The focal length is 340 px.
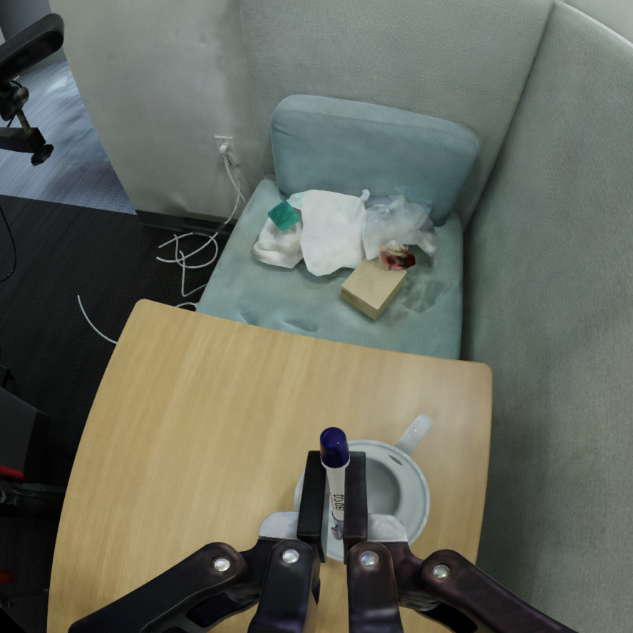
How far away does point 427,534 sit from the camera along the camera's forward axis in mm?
281

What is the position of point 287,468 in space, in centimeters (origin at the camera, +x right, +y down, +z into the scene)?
(-3.2, 15.9, 32.9)

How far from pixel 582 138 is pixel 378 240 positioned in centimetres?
46.1

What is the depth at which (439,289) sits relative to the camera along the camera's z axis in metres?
0.764

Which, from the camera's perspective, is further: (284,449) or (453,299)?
(453,299)

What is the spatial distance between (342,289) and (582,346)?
0.490 metres

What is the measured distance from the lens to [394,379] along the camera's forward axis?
36.2 centimetres

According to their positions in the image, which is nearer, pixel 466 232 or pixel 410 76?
pixel 410 76

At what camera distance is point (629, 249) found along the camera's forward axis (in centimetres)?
22.9

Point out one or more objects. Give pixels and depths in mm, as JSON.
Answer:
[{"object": "small carton", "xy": [359, 286], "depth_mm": 703}, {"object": "clear plastic bag", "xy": [405, 222], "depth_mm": 702}]

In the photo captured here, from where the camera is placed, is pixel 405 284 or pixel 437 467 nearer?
pixel 437 467

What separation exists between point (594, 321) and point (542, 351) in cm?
11.8

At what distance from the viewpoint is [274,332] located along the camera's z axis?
40.3cm

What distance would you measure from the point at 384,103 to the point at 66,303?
1588mm

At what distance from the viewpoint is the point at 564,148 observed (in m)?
0.360

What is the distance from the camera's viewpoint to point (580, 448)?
265 mm

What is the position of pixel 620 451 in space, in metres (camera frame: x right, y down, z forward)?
(0.266, 0.139, 0.203)

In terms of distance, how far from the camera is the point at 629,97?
7.68 inches
